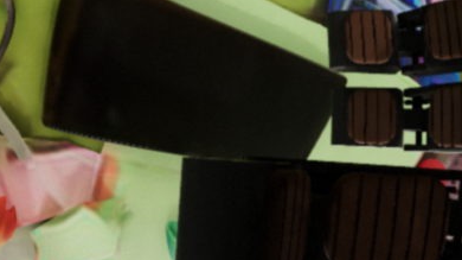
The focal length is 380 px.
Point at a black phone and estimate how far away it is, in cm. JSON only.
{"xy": [231, 82], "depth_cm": 19.8}
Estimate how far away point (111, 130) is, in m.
0.196
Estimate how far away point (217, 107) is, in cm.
20.3
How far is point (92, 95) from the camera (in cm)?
18.4
